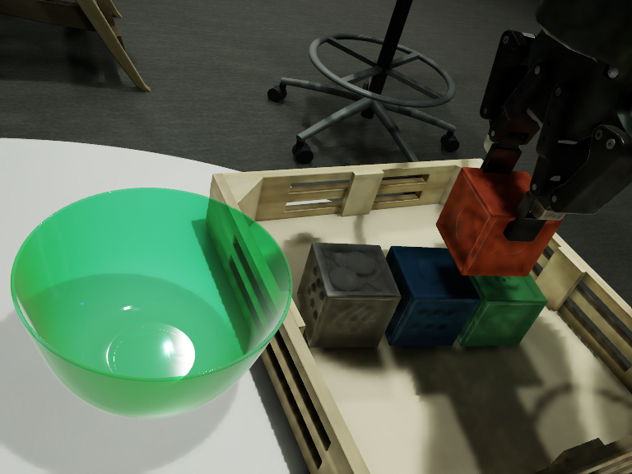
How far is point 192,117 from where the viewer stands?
6.700ft

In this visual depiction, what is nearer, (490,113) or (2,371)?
(2,371)

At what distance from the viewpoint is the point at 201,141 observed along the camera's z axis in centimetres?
193.7

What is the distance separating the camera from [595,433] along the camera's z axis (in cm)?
41.4

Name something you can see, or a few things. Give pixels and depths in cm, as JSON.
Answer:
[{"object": "gray block", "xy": [364, 292], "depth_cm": 39.1}, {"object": "green bowl", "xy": [133, 342], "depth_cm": 38.4}, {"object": "swivel chair", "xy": [377, 105], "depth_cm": 205.6}, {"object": "armchair", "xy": [89, 12], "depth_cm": 184.9}]

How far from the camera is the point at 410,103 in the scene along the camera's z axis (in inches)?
72.17

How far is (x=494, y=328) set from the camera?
1.463ft

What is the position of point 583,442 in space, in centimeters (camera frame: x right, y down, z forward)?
(18.8, 14.4, 40.6)

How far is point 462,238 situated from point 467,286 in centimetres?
4.4

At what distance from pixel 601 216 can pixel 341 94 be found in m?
1.074

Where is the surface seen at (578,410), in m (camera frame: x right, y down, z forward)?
(0.195, 0.128, 0.427)

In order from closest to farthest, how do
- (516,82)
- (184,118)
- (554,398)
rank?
1. (516,82)
2. (554,398)
3. (184,118)

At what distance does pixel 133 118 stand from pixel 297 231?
1.611 meters

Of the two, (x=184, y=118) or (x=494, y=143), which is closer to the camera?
(x=494, y=143)

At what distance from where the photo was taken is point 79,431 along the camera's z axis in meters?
0.333

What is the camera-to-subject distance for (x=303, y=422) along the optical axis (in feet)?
1.168

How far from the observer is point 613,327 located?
0.462 m

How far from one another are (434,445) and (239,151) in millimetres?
1662
